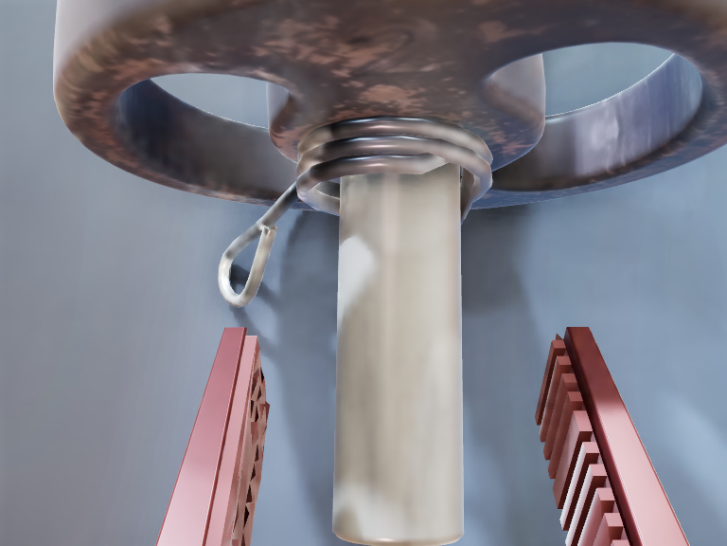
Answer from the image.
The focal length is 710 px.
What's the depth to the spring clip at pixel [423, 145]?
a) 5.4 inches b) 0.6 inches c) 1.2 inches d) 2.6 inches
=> a
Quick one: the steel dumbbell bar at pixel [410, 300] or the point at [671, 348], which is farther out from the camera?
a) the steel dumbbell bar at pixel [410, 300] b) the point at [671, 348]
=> b
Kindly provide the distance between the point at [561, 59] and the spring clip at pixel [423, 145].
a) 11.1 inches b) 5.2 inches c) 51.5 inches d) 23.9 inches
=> b
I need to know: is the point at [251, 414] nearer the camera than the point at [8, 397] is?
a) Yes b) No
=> a
